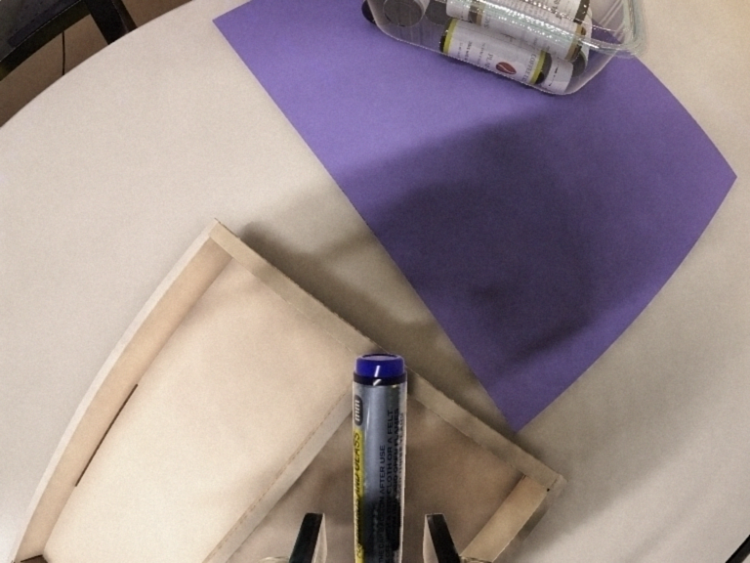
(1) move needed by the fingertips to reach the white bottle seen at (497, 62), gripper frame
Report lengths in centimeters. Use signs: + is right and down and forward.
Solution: (6.9, -22.0, 5.7)
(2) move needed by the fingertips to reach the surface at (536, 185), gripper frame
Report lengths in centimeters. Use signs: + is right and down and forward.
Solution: (8.4, -14.6, 5.5)
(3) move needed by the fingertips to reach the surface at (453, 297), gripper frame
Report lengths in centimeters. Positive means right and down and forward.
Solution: (3.5, -8.9, 4.1)
